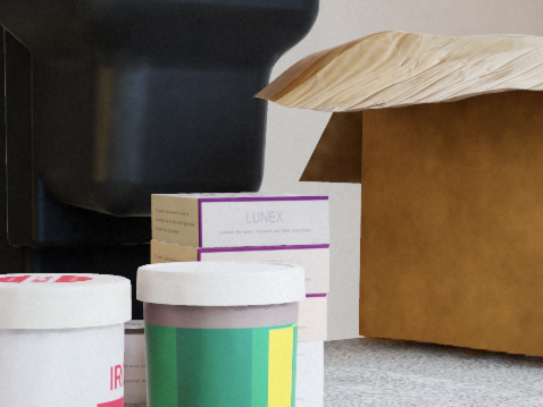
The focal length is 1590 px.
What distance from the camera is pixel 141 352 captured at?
0.96 metres

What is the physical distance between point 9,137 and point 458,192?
1.570 feet

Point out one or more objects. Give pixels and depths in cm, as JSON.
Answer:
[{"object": "medicine box", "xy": [170, 219], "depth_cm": 88.7}, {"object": "white tub", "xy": [18, 387], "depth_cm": 70.2}]

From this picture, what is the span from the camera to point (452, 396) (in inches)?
38.88

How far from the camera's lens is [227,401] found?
2.434ft

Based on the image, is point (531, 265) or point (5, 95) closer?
point (531, 265)

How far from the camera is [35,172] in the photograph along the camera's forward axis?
1429 millimetres

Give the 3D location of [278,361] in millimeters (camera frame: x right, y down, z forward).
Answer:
(4, 75, 753)

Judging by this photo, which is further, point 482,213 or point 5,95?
point 5,95

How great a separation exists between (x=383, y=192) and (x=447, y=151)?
7.6 centimetres

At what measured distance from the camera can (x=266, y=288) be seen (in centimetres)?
74.2

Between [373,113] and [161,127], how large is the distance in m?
0.20

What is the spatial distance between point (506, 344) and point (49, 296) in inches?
20.21

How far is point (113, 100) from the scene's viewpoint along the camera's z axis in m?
1.34

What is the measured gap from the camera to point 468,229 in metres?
1.16

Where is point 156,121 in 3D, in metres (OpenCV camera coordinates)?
(-0.098, -0.069, 1.350)

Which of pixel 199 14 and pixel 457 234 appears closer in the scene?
pixel 457 234

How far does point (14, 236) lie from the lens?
4.781 feet
